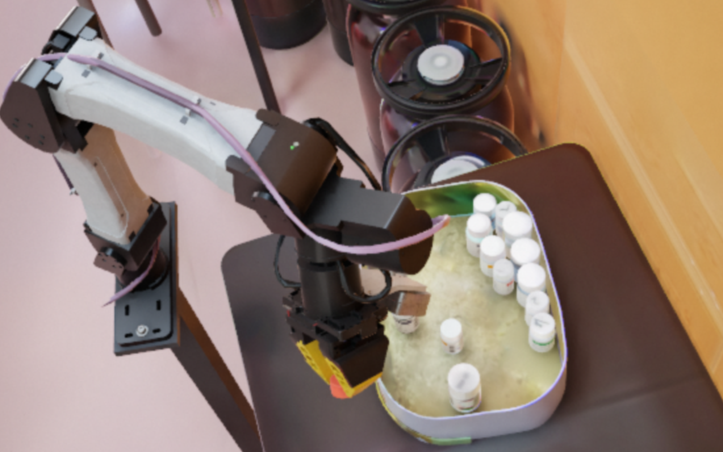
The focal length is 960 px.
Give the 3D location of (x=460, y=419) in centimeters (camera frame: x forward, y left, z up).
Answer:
(101.7, -10.5, -20.4)

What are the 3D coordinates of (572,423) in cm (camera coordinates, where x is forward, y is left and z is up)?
(107.1, -23.4, -22.0)

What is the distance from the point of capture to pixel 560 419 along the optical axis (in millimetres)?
1075

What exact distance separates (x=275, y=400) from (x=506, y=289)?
0.303 meters

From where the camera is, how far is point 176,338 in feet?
3.865

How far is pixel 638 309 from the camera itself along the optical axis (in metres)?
1.133

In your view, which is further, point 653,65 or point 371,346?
point 653,65

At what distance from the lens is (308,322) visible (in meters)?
0.887

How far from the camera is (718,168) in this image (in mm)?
912

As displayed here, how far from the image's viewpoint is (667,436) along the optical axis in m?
1.050

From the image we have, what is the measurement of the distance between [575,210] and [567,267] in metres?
0.082

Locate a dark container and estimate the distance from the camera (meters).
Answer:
[467,90], 1.572 meters

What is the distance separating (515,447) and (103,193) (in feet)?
1.718

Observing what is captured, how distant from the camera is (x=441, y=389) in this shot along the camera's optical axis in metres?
1.106

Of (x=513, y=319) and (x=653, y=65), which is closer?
(x=653, y=65)

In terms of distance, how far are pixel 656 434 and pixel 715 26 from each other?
45.6cm

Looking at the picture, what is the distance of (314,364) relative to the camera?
949 millimetres
